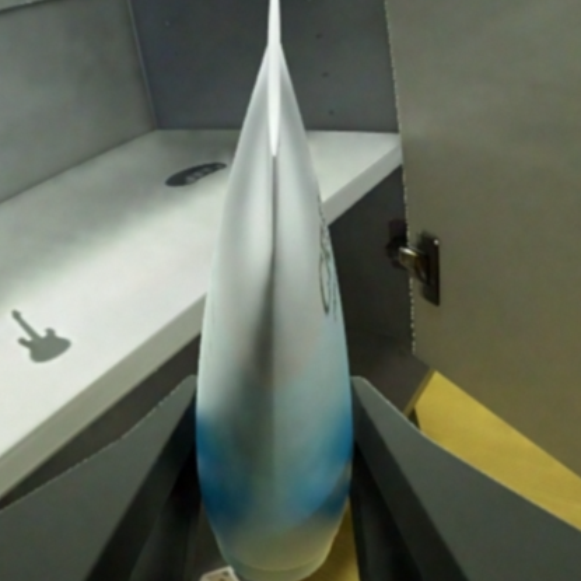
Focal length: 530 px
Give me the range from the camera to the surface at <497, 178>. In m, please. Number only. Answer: 0.295
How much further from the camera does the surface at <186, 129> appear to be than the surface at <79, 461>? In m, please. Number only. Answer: 0.095
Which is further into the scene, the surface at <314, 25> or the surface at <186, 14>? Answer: surface at <186, 14>
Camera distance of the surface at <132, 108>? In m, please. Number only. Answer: 0.503
